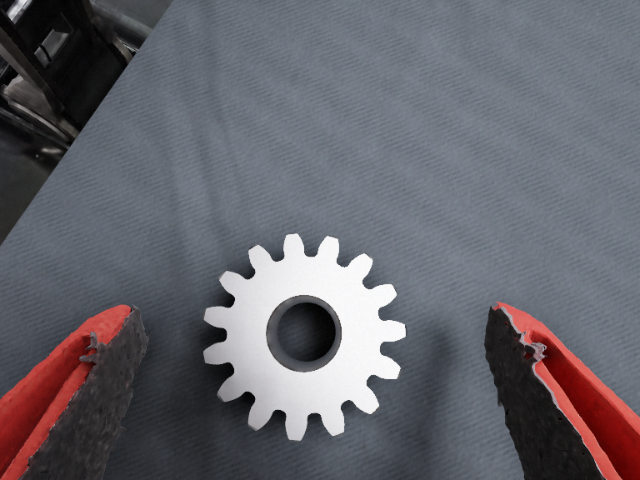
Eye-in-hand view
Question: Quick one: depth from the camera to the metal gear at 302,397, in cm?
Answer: Somewhere near 9.5cm.

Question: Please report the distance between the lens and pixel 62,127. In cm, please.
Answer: Pixel 62,127 sits about 68.2cm away.

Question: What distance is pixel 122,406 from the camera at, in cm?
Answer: 8.9cm.

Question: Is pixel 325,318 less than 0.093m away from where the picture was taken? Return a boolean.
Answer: false

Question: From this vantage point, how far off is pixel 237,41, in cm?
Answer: I'd say 13.7cm.

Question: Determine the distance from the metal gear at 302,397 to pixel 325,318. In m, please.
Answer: 0.031m

